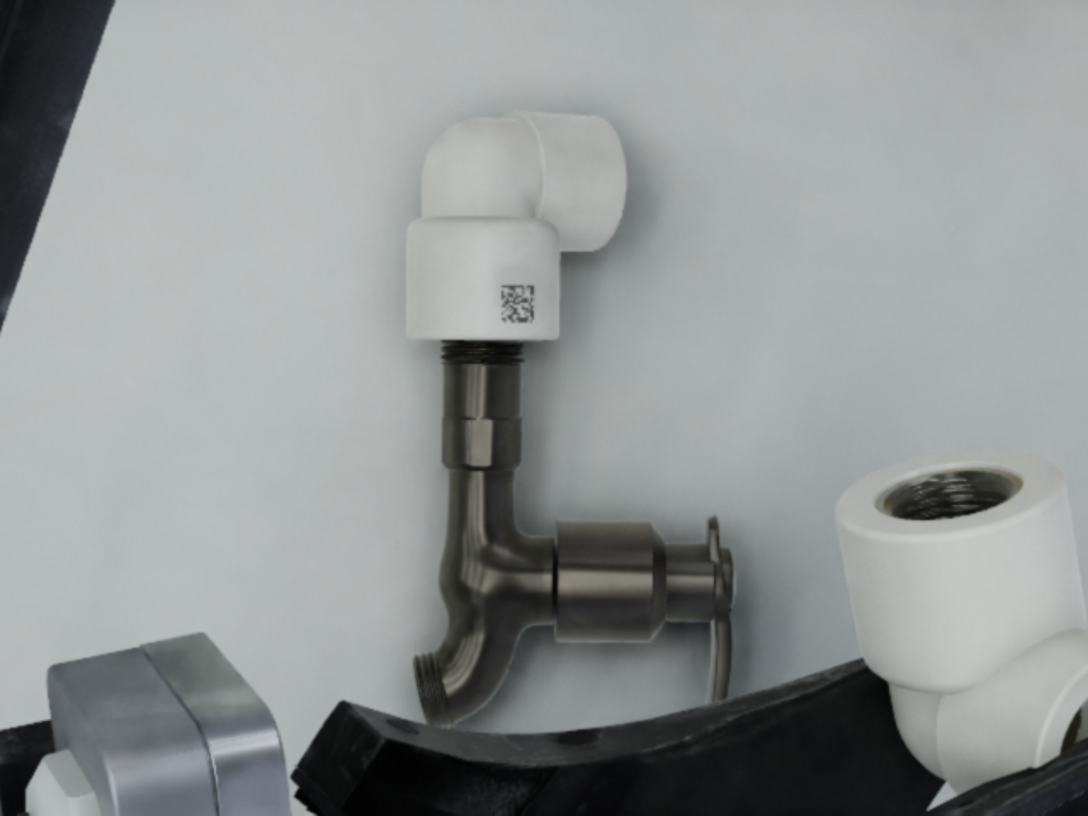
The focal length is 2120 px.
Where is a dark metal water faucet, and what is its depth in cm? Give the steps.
Location: (490, 573)
Endpoints: (445, 532), (729, 549)
Apparent size = sqrt((729 - 445)^2 + (549 - 532)^2) = 285 px
Real size: about 6.8 cm
Distance from the camera = focal length * real size / apparent size = 2120 * 6.8 / 285 = 50.6 cm
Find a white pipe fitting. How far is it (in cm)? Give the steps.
Location: (963, 665)
Endpoints: (858, 643), (1082, 594)
Apparent size = sqrt((1082 - 858)^2 + (643 - 594)^2) = 229 px
Real size: about 3.6 cm
Distance from the camera = focal length * real size / apparent size = 2120 * 3.6 / 229 = 33.3 cm
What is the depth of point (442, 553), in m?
0.517
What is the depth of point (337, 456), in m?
0.534
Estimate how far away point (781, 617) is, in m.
0.535
